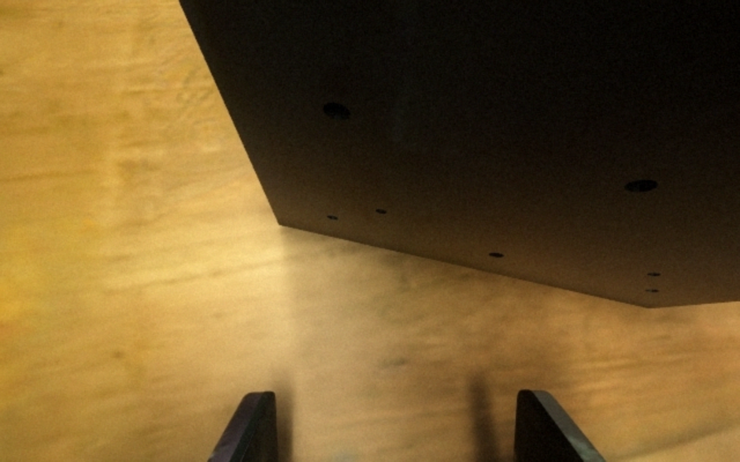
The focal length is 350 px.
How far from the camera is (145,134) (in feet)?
0.40

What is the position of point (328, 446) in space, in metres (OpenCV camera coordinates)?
(-0.012, 0.063, 0.102)

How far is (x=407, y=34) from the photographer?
37 millimetres

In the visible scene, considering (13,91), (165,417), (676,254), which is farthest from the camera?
(13,91)

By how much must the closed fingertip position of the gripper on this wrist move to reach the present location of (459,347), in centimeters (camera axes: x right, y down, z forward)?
(2.4, -0.7, 3.2)

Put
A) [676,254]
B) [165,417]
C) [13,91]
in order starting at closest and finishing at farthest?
[676,254] < [165,417] < [13,91]

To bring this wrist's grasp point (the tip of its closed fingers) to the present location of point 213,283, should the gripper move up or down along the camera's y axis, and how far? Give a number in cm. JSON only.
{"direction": "up", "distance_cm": 2.8}

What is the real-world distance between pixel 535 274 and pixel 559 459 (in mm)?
61

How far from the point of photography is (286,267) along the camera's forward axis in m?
0.12

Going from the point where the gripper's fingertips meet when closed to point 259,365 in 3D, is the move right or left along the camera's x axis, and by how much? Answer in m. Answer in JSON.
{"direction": "left", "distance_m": 0.039}

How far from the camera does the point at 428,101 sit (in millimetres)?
46

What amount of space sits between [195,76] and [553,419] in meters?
0.15

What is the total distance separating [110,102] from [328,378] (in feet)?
0.40

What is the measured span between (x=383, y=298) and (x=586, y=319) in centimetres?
7.2

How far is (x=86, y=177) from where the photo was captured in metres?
0.12

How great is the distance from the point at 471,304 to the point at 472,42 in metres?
0.10

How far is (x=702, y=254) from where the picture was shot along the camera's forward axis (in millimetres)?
74

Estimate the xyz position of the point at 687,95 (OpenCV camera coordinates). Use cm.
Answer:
(3.4, -1.4, 3.7)

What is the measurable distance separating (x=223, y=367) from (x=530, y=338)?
99 mm

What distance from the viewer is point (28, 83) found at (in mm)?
124

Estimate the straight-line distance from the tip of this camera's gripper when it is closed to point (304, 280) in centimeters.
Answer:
5.1

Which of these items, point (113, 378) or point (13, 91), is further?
point (13, 91)

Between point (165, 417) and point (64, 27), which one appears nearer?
point (165, 417)

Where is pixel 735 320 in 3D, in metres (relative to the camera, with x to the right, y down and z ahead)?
(0.134, 0.033, 0.129)

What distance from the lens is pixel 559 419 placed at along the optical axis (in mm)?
66

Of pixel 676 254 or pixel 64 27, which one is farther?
pixel 64 27

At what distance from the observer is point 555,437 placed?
6.2 centimetres
